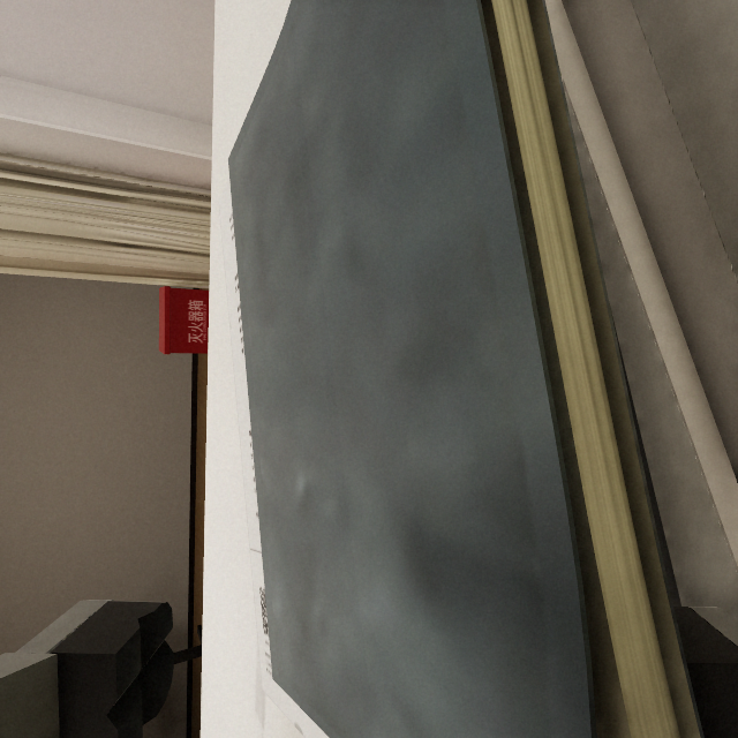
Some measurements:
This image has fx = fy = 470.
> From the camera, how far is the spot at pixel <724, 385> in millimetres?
103 millimetres
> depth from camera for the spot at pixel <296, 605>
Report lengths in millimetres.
149 millimetres
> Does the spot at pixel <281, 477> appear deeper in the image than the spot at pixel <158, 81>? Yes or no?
no
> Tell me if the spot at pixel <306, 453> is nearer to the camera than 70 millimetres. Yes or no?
no
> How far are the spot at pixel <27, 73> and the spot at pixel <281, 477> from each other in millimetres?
1615 millimetres
